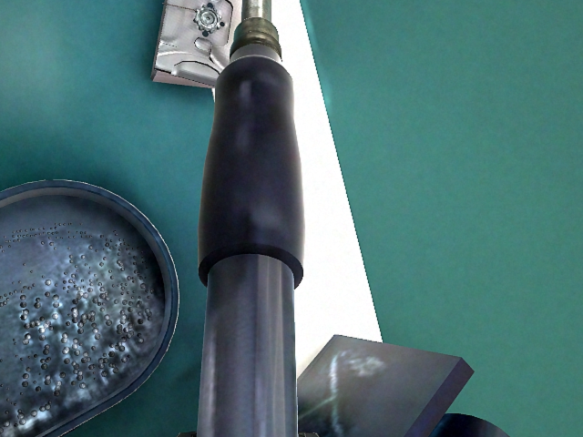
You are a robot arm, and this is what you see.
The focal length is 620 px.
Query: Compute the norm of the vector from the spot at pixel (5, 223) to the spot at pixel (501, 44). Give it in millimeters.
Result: roughly 250 millimetres
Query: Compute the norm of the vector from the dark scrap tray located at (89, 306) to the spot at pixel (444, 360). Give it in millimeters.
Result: roughly 125 millimetres
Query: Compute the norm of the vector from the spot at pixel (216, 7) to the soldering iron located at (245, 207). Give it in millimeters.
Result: roughly 160 millimetres
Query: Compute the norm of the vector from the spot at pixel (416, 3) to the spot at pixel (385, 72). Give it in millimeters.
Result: roughly 42 millimetres
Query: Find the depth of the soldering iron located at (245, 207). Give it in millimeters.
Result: roughly 113 millimetres
